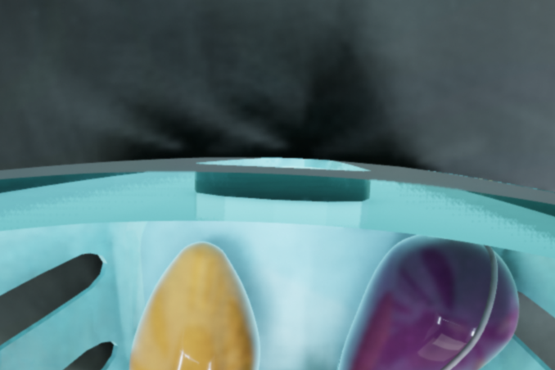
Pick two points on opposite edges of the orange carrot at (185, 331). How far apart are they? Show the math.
True size ≈ 3.2 cm
Edge pixels: (135, 331), (257, 331)
Size in the image = 257 − 135 = 122 px
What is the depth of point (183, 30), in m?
0.106
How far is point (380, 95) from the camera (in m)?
0.104
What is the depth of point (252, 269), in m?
0.123
